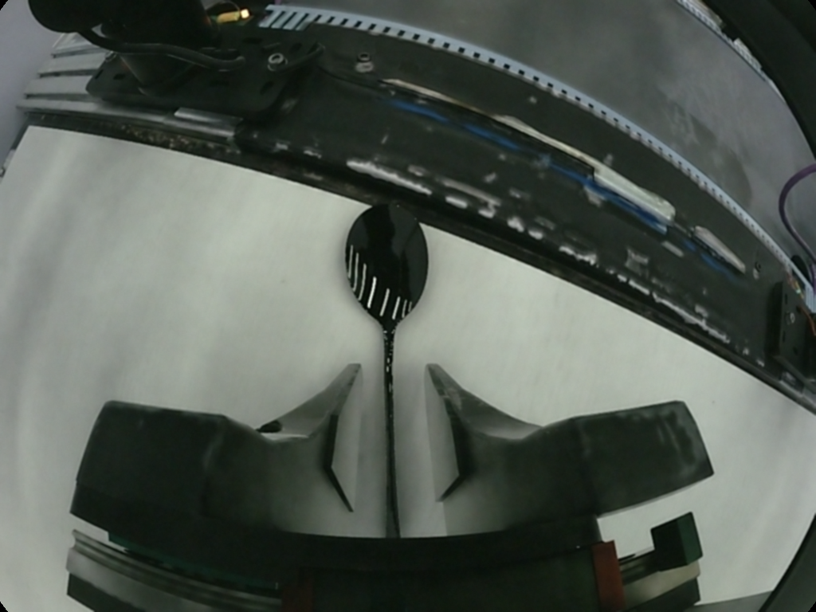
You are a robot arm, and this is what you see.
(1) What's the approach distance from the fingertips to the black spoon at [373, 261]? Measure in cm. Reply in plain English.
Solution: The remaining forward travel before the fingers are even with the black spoon at [373, 261] is 4.8 cm.
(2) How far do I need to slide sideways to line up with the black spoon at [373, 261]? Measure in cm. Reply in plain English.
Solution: Relative to the jaws, the side-to-side position of the black spoon at [373, 261] is 0.8 cm left.
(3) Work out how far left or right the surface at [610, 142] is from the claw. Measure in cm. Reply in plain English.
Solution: Measured sideways from the fingers, the position of the surface at [610, 142] is 14.8 cm right.
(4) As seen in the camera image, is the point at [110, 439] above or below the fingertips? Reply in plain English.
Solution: The point at [110, 439] appears below the fingertips in the camera image.
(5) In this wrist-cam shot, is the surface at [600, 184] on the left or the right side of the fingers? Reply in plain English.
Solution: To line up with the surface at [600, 184], the gripper must shift right.
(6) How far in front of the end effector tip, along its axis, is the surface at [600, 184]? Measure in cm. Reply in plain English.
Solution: The gripper's remaining advance to be level with the surface at [600, 184] is 9.0 cm.
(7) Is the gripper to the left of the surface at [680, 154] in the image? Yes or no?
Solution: yes
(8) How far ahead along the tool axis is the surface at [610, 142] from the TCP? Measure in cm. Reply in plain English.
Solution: For the fingertips to be even with the surface at [610, 142], the arm must advance 12.4 cm.
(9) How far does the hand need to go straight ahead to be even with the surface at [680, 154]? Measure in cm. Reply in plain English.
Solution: For the fingertips to be even with the surface at [680, 154], the arm must advance 13.3 cm.
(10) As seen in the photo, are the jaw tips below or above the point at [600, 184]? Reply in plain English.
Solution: The jaw tips appear below the point at [600, 184] in the photo.
